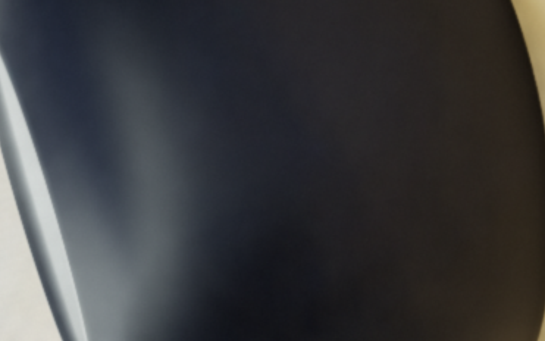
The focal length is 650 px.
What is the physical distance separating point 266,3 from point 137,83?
2.1 centimetres

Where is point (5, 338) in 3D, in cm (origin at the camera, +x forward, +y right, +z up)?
(37.0, -15.3, -9.6)

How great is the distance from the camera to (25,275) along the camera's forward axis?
0.377 metres

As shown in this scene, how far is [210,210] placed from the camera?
9.0 centimetres

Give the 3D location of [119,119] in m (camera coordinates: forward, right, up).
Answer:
(0.092, -0.022, 0.007)

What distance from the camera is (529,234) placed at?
0.100 meters

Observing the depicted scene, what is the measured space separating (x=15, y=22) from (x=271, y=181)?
0.054 meters

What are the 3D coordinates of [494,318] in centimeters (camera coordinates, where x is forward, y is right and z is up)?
(10.3, 3.5, -2.4)

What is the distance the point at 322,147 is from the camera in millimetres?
89

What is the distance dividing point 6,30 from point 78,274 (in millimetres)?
44

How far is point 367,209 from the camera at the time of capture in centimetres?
9.1

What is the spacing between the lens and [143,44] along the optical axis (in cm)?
9.1

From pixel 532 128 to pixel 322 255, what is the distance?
37 millimetres

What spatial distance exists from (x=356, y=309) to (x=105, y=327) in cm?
4.2

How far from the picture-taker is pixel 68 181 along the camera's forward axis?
101mm

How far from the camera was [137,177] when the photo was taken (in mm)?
92

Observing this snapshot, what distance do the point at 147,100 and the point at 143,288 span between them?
2.8cm

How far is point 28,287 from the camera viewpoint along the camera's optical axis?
1.238 ft
